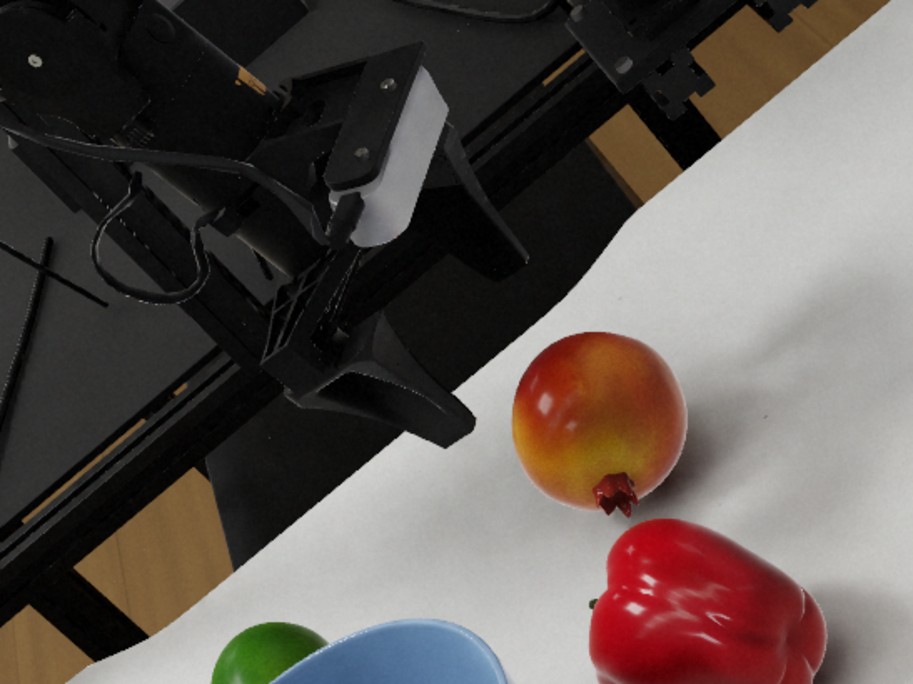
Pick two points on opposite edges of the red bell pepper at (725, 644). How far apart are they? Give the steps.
True span ≈ 8.6 cm
Edge pixels: (602, 594), (812, 680)
Apparent span = √((812 − 602)² + (680 − 594)²) = 227 px
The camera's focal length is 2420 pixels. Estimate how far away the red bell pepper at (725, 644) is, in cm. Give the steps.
Distance from the camera = focal length × true span ÷ apparent span = 2420 × 8.6 ÷ 227 = 91.7 cm
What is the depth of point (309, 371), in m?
0.975
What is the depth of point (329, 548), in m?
1.244
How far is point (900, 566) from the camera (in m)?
0.943
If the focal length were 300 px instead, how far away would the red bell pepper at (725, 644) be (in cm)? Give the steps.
Distance from the camera = focal length × true span ÷ apparent span = 300 × 8.6 ÷ 227 = 11.4 cm
